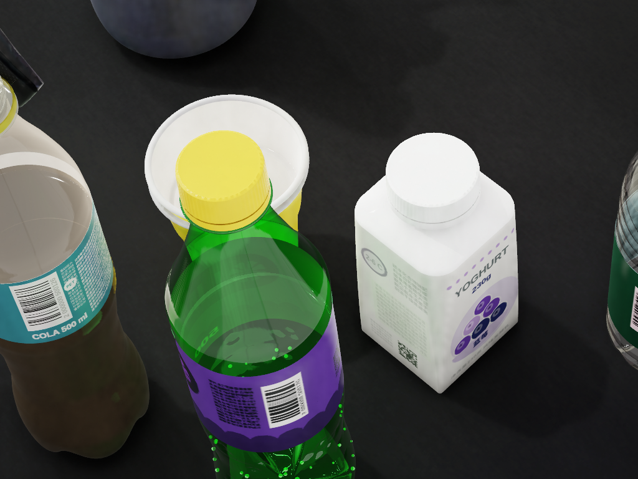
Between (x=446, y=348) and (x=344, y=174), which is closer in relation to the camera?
(x=446, y=348)

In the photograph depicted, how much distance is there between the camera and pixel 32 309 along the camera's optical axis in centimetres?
65.2

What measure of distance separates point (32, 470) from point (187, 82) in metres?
0.236

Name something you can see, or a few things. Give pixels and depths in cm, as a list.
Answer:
- green soda bottle (247, 368): 60.5 cm
- white container (419, 301): 72.4 cm

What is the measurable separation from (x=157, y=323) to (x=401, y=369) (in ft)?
0.400

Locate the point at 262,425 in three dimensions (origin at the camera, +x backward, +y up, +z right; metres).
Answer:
(-0.641, -0.071, -0.022)

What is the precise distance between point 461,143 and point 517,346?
13.0cm

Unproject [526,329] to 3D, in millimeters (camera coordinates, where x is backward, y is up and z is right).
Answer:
(-795, -42, 98)

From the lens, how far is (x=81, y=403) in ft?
2.386

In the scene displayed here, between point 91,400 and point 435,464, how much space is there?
0.517ft

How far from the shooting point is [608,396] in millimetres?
771

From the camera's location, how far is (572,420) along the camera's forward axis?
76.6 cm

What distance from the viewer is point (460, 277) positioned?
0.711 metres

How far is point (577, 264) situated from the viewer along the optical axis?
81.3 cm

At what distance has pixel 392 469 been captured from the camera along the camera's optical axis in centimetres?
75.9

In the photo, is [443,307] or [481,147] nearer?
[443,307]

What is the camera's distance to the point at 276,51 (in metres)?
0.905

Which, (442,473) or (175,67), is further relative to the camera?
(175,67)
